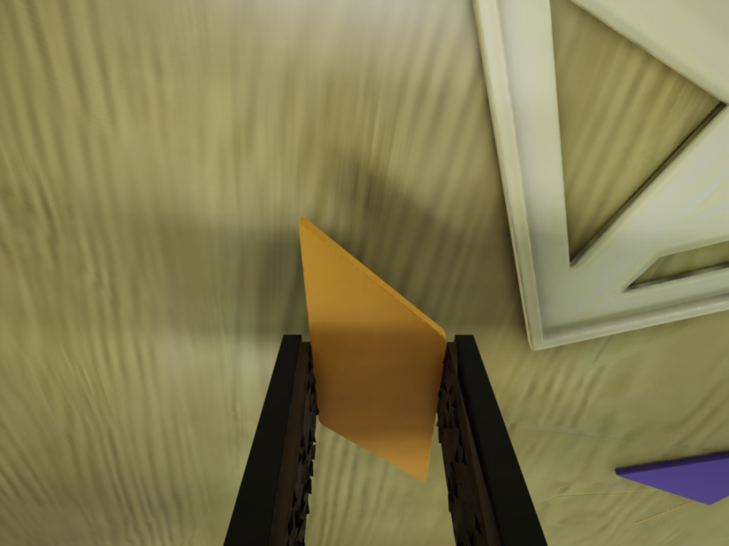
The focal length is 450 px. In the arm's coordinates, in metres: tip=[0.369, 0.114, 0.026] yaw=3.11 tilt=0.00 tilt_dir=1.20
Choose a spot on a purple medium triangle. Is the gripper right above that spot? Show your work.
Purple medium triangle: pixel (704, 470)
Going straight down, the gripper lands at: (374, 285)
Gap right in the picture ≈ 0.142 m
Gap up in the picture ≈ -0.099 m
Picture right, in the arm's axes = (cos(yaw), sin(yaw)) = (cos(3.11), sin(3.11)) = (-1.000, 0.032)
Picture up, in the arm's axes = (-sin(yaw), cos(yaw)) = (-0.032, -1.000)
Move = gap right × picture right + gap up × picture up = 0.142 × (-1.000, 0.032) + (-0.099) × (-0.032, -1.000) = (-0.139, 0.104) m
New position = tip + move = (0.369, 0.114) + (-0.139, 0.104) = (0.230, 0.218) m
Distance to move = √((-0.139)² + 0.104²) = 0.174 m
Lined up (within 0.02 m)? 0.174 ≥ 0.02, so no
